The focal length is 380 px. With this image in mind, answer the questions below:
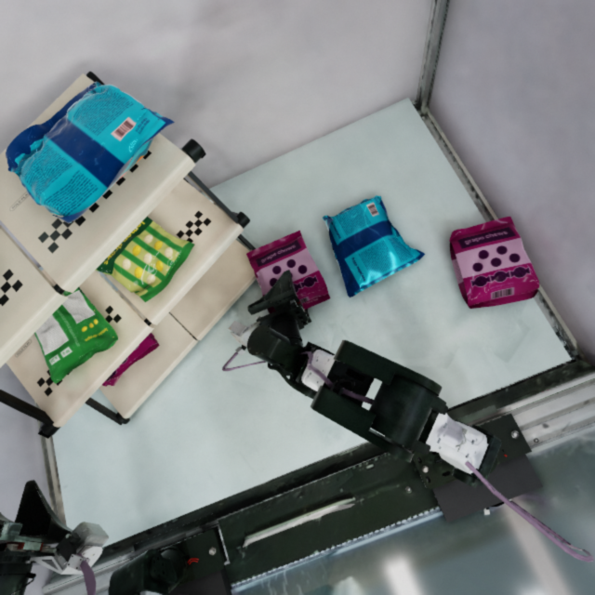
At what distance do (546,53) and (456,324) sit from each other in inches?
18.88

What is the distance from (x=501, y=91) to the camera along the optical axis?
69.2 centimetres

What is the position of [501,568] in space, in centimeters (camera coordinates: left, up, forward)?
(-35.8, -47.6, 67.6)

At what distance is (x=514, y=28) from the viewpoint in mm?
600

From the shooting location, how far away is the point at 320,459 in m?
0.782

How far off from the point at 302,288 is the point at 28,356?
1.729 ft

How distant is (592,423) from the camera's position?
27.89 inches

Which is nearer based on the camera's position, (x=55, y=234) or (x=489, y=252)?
(x=55, y=234)

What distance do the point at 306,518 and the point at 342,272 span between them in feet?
1.646

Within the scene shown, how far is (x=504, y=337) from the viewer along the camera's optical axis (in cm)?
78.0

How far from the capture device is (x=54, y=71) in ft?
2.036

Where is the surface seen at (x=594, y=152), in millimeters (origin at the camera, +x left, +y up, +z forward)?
(-428, 210, 554)

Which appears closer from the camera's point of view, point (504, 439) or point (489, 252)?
point (504, 439)

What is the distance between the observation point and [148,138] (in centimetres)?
46.9

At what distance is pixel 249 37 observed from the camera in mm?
688

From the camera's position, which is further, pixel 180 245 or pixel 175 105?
pixel 175 105

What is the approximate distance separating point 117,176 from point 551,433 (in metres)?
0.839
